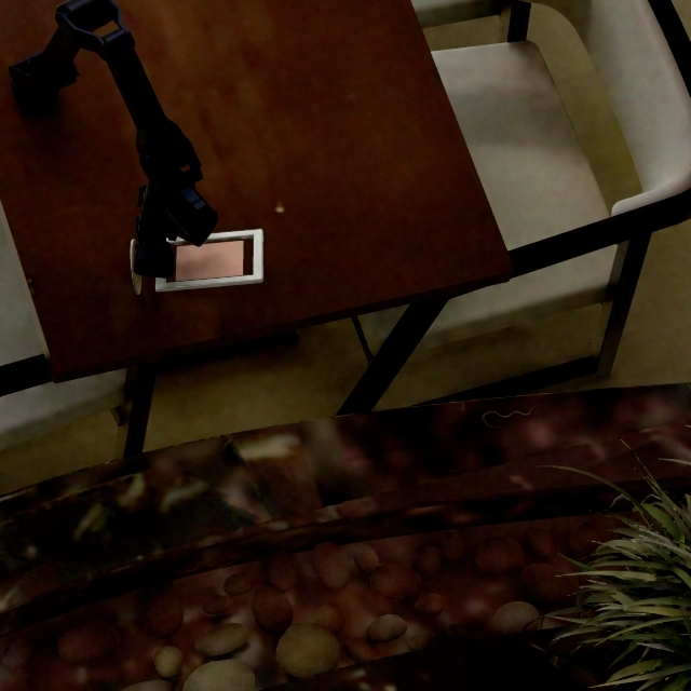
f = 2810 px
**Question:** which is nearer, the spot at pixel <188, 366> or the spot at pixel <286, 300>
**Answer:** The spot at pixel <286, 300>.

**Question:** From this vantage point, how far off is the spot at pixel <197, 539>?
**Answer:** 16.4 ft.

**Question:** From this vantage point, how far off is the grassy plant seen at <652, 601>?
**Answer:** 15.5 ft.

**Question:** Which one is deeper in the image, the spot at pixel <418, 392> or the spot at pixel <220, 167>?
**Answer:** The spot at pixel <418, 392>.

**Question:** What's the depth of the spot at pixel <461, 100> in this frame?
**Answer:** 17.2 ft.

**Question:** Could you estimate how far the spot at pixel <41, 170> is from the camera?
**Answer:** 15.1 ft.

